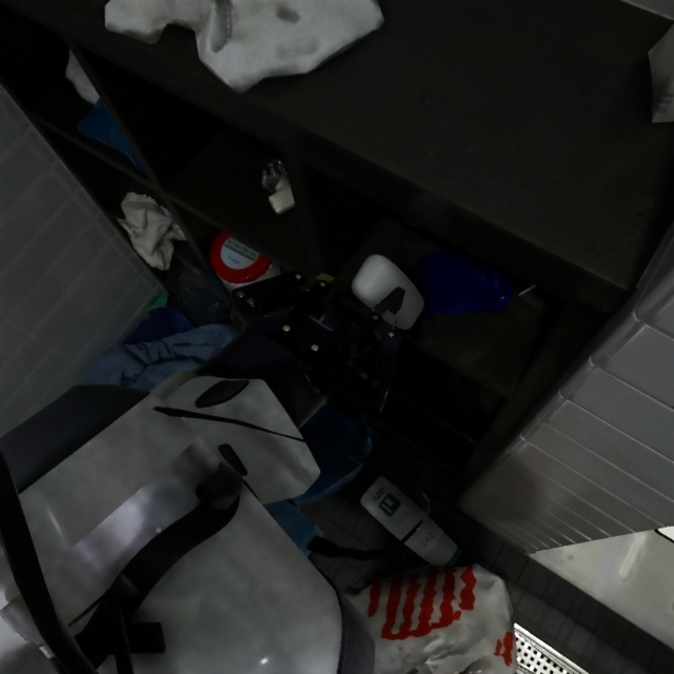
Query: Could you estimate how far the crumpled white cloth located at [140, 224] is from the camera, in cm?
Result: About 100.9cm
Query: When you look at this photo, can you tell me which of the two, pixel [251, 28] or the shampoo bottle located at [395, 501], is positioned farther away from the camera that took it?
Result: The shampoo bottle located at [395, 501]
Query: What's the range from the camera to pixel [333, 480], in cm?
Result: About 111.1cm
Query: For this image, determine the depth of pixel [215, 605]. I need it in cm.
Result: About 21.5cm
